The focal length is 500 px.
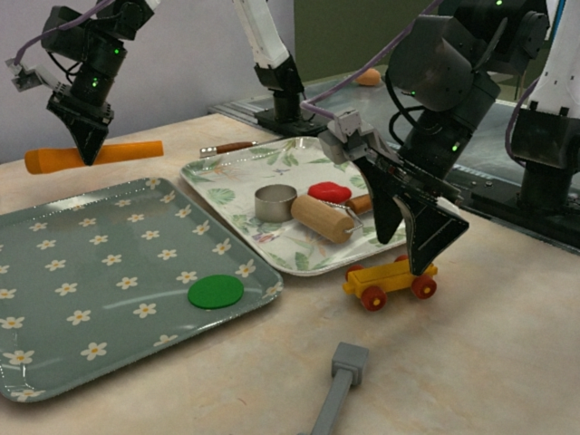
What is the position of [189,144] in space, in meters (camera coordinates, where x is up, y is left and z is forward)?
(0.163, 0.224, 1.111)

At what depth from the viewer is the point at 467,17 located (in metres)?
0.494

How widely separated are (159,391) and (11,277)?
1.029 ft

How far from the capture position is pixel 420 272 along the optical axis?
1.777 ft

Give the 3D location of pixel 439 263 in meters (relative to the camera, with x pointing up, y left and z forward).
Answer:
(-0.060, -0.195, 0.649)

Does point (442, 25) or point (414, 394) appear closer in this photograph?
point (442, 25)

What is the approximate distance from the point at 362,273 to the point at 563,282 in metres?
0.247

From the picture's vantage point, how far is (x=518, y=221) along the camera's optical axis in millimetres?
728

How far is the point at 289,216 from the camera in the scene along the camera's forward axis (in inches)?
29.85

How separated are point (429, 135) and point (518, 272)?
247 mm

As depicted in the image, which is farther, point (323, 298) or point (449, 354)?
point (323, 298)

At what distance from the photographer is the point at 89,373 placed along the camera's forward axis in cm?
49.5

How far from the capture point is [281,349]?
520mm

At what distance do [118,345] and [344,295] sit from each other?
26.1 cm

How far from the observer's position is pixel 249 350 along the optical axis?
521 mm

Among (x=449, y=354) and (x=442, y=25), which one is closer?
(x=442, y=25)

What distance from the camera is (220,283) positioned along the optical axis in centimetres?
61.6
